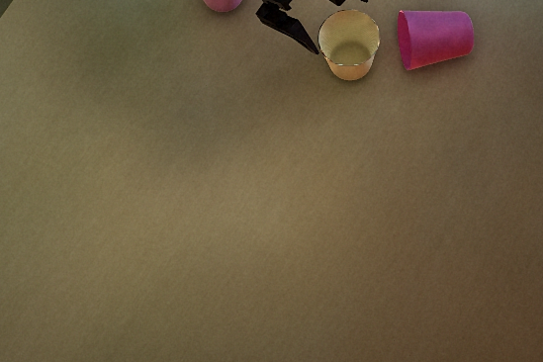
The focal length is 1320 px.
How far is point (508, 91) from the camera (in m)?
1.69
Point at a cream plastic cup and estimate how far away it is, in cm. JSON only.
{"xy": [359, 39], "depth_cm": 171.7}
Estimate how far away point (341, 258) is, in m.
1.64
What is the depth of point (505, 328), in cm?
158.8
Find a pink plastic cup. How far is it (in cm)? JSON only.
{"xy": [448, 40], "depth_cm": 166.0}
